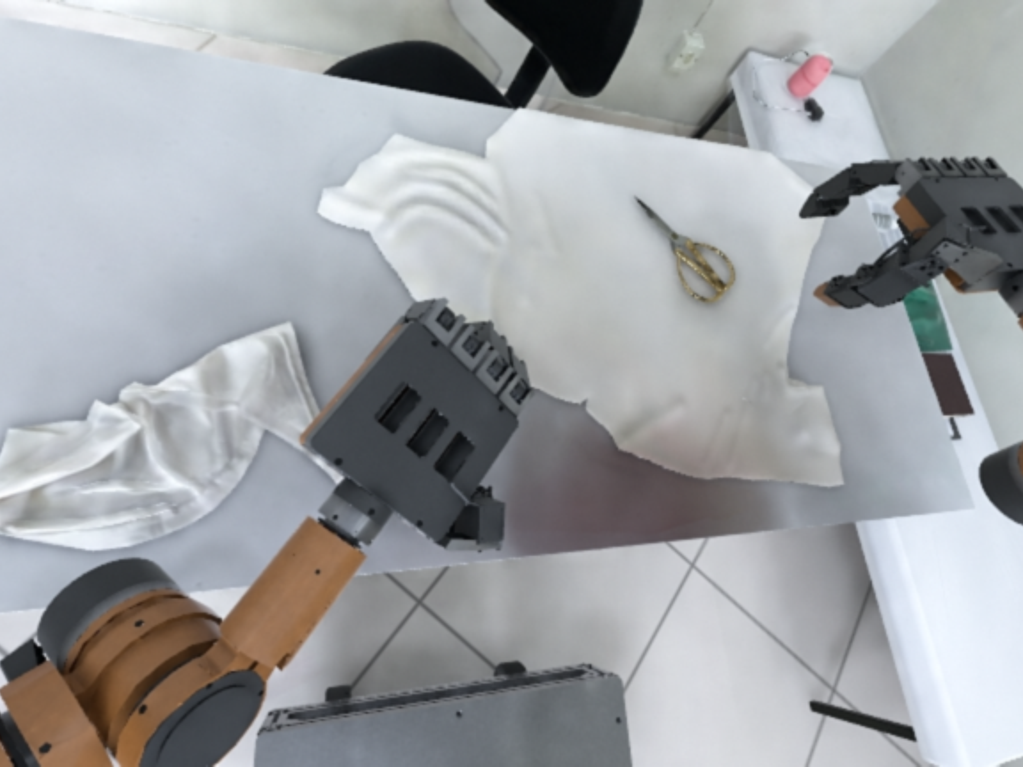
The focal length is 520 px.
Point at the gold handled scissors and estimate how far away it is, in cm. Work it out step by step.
Pixel: (663, 224)
Opposite edges: (644, 211), (724, 291)
Size in the image = sqrt((724 - 644)**2 + (291 - 211)**2) = 113 px
Physical size ~ 15.9 cm
Distance from the camera = focal length * physical size / size in the image = 520 * 15.9 / 113 = 73.2 cm
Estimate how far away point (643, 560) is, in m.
1.348
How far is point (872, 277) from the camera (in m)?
0.508
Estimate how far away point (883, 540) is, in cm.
113.8
